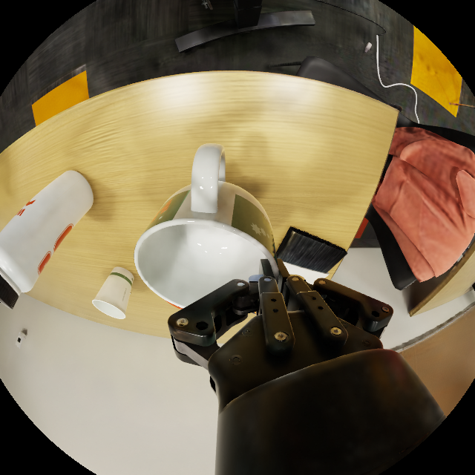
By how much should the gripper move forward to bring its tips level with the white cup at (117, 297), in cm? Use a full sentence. The along-axis distance from the fingertips to the white cup at (117, 297) works out to 14.1 cm.
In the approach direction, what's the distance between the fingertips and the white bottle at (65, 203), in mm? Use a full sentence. The approach-axis offset between the TCP and the white bottle at (65, 203) is 55 mm.
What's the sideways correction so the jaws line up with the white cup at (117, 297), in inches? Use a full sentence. The lateral offset of the white cup at (117, 297) from the gripper fingertips is 11.5 in left.
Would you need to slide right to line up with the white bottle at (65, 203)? No
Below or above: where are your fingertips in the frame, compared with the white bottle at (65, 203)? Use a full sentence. In the frame, the fingertips are below the white bottle at (65, 203).
